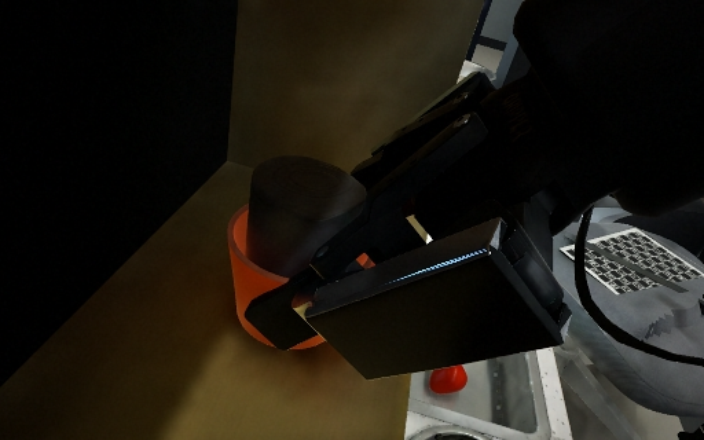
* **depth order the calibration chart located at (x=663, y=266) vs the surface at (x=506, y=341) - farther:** The calibration chart located at (x=663, y=266)
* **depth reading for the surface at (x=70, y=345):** 17.1cm
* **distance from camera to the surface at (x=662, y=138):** 10.6cm
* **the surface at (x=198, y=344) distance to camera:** 18.3cm
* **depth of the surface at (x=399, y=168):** 14.2cm
